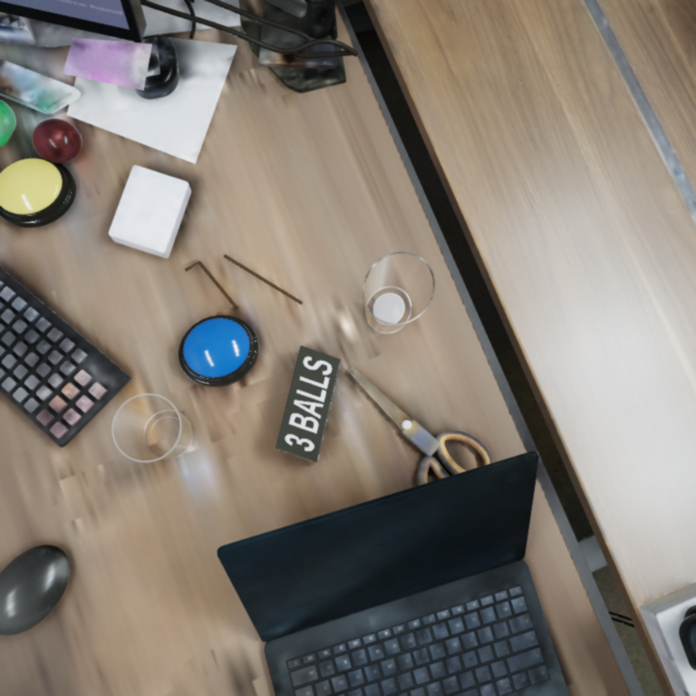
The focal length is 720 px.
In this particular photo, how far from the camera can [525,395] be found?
5.591 feet

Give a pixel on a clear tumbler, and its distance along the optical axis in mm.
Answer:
[148, 438], 833 mm

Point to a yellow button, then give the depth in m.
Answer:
(33, 190), 0.844 m

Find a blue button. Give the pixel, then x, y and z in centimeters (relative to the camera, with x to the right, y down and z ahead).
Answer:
(228, 349), at (-13.6, 0.2, 82.0)

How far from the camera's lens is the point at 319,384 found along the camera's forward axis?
2.675 ft

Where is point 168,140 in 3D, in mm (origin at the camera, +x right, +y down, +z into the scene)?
(-226, -260, 900)

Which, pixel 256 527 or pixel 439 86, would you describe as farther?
pixel 439 86

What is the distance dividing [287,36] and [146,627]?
0.74 metres

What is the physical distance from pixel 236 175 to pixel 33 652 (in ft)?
1.97

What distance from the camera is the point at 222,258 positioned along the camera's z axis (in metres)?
0.88

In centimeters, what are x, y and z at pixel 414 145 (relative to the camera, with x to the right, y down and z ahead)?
(16.8, -50.9, 180.2)

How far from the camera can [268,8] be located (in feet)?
3.04

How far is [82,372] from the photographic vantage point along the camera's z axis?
2.706 ft

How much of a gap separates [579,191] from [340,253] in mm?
299

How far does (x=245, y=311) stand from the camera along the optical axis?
0.87 m

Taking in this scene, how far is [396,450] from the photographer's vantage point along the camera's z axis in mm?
850

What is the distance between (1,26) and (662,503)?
3.174 feet

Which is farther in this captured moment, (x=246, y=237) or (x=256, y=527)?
(x=246, y=237)

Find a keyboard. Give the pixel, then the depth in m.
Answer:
[77, 371], 0.831 m

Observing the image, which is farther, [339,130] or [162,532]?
[339,130]

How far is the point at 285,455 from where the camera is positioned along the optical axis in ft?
2.76
